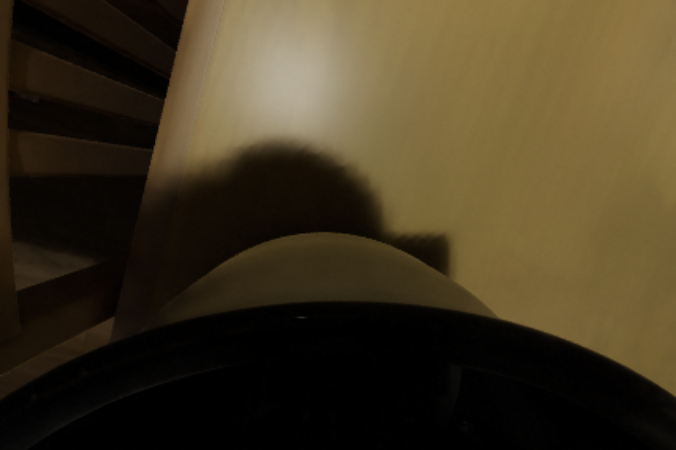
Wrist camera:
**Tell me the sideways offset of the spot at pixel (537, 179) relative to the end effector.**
In the left-right direction, the spot at pixel (537, 179) is displaced from the claw by 13.7 cm right.

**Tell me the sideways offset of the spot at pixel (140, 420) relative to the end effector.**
In the left-right direction, the spot at pixel (140, 420) is displaced from the claw by 11.2 cm left.

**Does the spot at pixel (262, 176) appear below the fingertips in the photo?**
No.

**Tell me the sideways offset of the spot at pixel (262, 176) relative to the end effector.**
In the left-right direction, the spot at pixel (262, 176) is displaced from the claw by 4.6 cm left.

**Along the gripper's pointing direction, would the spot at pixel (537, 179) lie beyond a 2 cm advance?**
Yes.

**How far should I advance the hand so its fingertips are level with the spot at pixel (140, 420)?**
Ignoring sideways offset, the spot at pixel (140, 420) is ahead of the fingertips along the tool axis by 2.6 cm.

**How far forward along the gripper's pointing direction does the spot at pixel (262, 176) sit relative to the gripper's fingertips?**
In the gripper's forward direction, the gap from the tips to the spot at pixel (262, 176) measures 4.5 cm.

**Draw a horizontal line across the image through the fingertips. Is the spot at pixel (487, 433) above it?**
No.

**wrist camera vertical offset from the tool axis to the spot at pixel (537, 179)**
For the arm to point straight at the spot at pixel (537, 179), its up/down shift in the gripper's own frame is 10.9 cm up.

